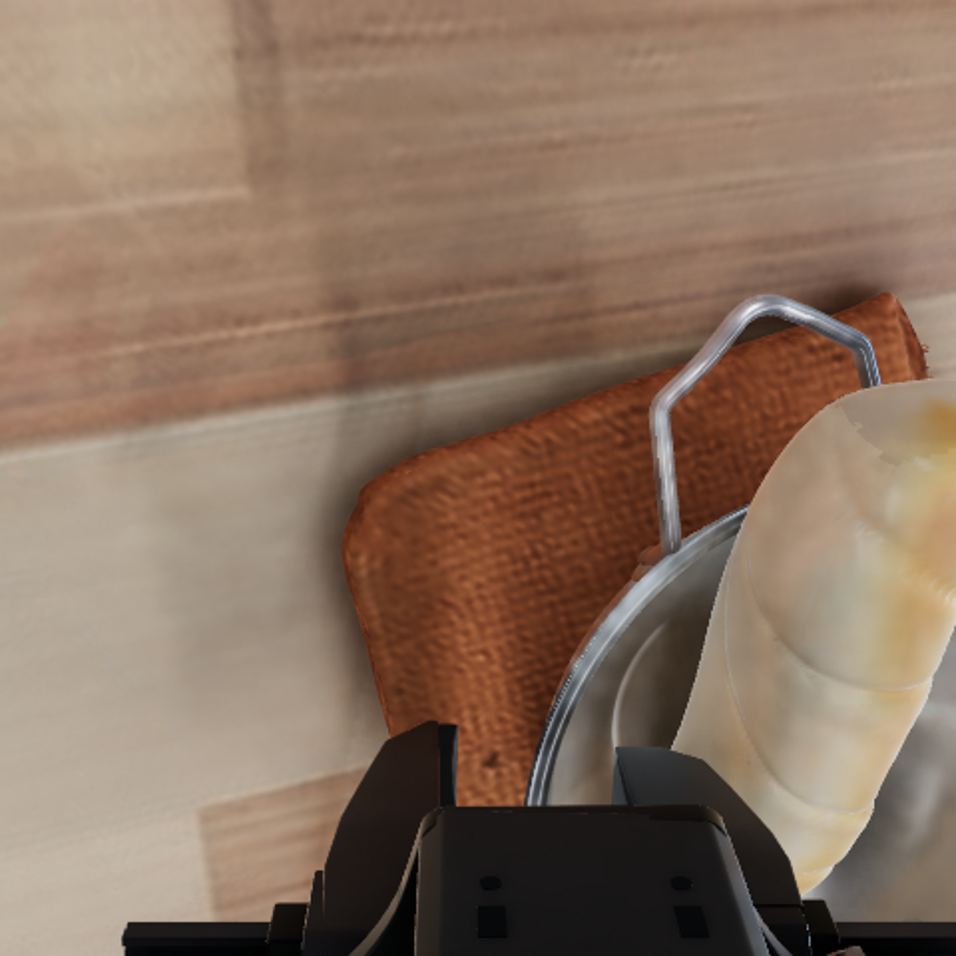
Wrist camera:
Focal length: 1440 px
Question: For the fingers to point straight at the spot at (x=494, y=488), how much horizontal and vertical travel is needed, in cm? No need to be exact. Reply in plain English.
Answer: Along its own axes, the gripper should go toward the spot at (x=494, y=488) by 1 centimetre to the left and 4 centimetres up.

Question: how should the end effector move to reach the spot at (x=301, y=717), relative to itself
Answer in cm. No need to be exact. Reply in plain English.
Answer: To land the fingertips on the spot at (x=301, y=717), translate the gripper 3 centimetres to the left, 0 centimetres up and 2 centimetres forward.

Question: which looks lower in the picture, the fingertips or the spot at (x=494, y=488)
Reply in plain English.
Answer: In the picture, the fingertips appear lower than the spot at (x=494, y=488).

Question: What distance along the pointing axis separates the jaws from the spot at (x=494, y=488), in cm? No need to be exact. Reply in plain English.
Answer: Only counting the approach direction, the spot at (x=494, y=488) is forward of the fingertip plane by 2 centimetres.

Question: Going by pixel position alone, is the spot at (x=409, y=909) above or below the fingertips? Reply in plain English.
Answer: In the image, the spot at (x=409, y=909) is below the fingertips.

